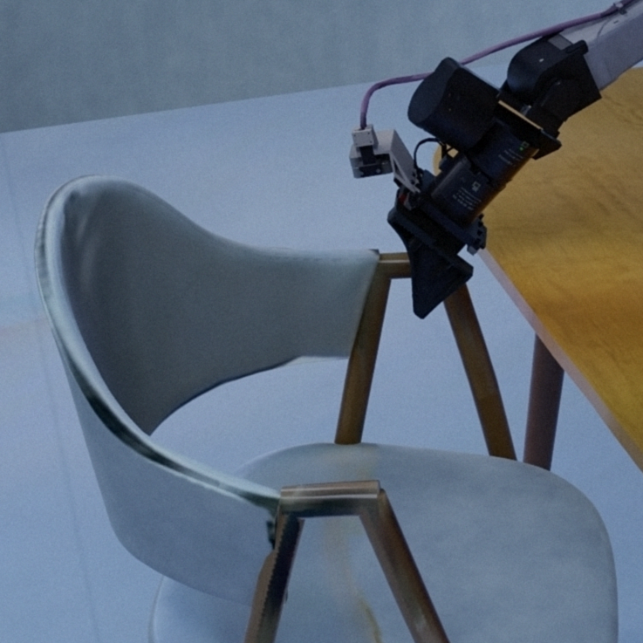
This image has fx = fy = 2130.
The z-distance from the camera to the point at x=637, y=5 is 2.03 m.
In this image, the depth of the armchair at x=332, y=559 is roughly 2.01 m.
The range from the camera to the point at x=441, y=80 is 2.00 m.
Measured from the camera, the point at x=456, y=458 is 2.18 m away.
